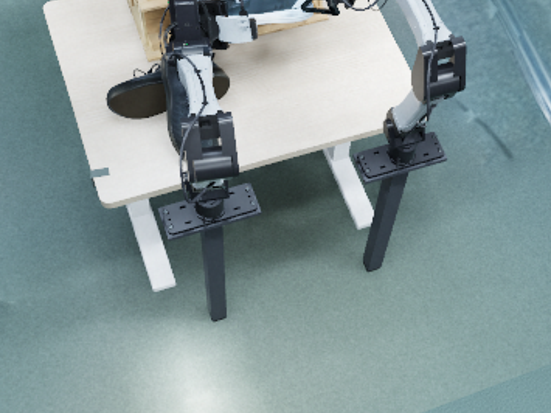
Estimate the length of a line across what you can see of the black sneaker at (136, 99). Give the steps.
Real size ≈ 9.9 cm
Endpoints: (131, 79), (141, 119)
Size in the image = √((141 − 131)² + (119 − 79)²) = 41 px
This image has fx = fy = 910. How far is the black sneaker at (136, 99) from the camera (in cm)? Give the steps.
Depth = focal length × real size / size in the image = 910 × 9.9 / 41 = 219.7 cm
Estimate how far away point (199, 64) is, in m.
1.713
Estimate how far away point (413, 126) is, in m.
1.984
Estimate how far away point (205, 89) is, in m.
1.664
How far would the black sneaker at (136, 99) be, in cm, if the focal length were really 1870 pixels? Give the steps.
Depth = focal length × real size / size in the image = 1870 × 9.9 / 41 = 451.5 cm
